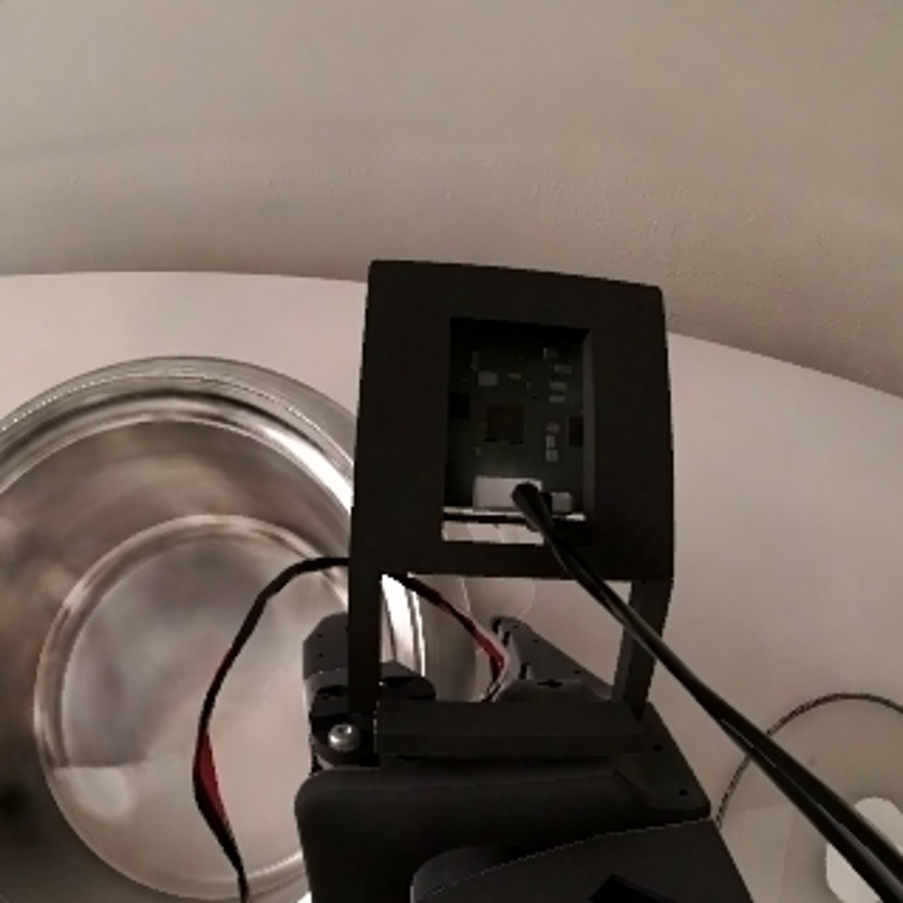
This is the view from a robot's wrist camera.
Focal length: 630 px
[request] Euclidean distance, fingertips → the point at x=26, y=457?
(A) 351 millimeters
(B) 244 millimeters
(C) 169 millimeters
[reply] C
